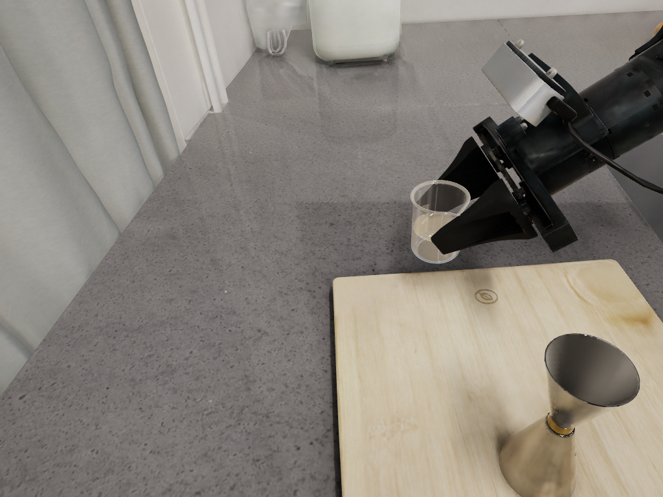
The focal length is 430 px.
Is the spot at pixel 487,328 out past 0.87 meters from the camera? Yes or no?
no
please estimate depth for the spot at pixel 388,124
Approximately 0.727 meters.
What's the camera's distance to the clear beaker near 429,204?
Close to 0.390 meters.
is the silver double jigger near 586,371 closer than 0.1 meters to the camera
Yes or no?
no
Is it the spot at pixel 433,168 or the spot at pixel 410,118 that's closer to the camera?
The spot at pixel 433,168 sits closer.
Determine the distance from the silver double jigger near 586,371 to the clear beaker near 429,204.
I'd say 0.196 meters.
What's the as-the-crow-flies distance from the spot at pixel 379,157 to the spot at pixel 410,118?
Just about 0.140 meters.
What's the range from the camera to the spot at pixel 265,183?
It's 0.615 meters away.
